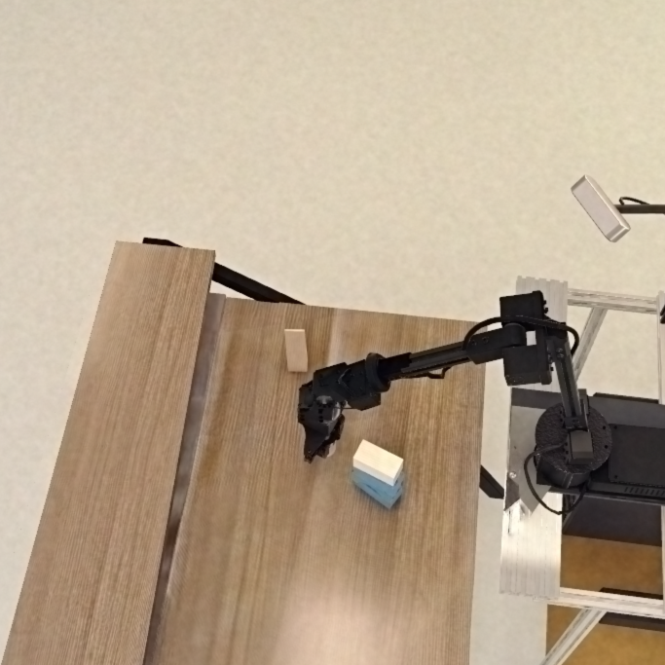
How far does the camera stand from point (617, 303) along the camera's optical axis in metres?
1.616

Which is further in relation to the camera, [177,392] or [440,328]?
[440,328]

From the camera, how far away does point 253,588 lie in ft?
4.513

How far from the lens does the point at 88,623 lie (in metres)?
1.223

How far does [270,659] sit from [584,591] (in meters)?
0.431

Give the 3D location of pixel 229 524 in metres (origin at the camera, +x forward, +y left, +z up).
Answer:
(1.420, 0.142, -0.264)

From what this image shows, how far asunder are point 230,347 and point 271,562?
0.339 m

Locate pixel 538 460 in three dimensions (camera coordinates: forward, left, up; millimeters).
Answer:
(1420, -283, -175)

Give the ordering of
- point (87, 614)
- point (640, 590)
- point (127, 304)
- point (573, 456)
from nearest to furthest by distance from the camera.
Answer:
point (87, 614)
point (573, 456)
point (127, 304)
point (640, 590)

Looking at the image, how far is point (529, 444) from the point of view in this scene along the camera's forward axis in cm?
147.1

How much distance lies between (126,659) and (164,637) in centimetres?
14.5

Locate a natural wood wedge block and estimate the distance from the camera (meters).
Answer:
(294, 354), 1.505 meters

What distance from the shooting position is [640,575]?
1.933 metres

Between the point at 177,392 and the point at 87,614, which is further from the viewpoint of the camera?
the point at 177,392

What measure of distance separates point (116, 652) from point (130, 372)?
369 mm

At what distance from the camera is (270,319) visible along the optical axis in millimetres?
1580

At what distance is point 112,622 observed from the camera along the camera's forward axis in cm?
122.4

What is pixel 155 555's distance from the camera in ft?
4.145
